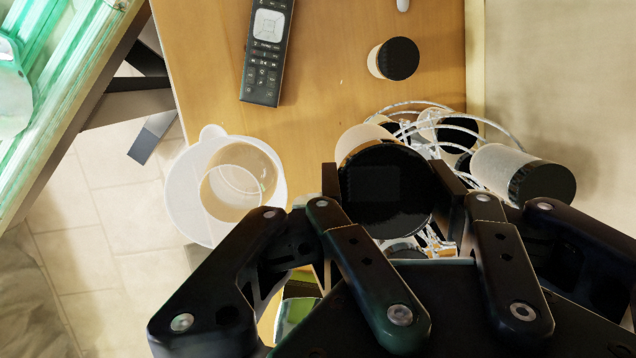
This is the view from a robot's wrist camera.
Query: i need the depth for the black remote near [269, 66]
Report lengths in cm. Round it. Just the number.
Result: 43
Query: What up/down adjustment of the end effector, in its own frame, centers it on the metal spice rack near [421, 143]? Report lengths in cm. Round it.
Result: down 9
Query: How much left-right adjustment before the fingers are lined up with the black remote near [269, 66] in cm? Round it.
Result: left 9
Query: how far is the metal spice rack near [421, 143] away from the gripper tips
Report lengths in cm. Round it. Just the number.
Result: 33
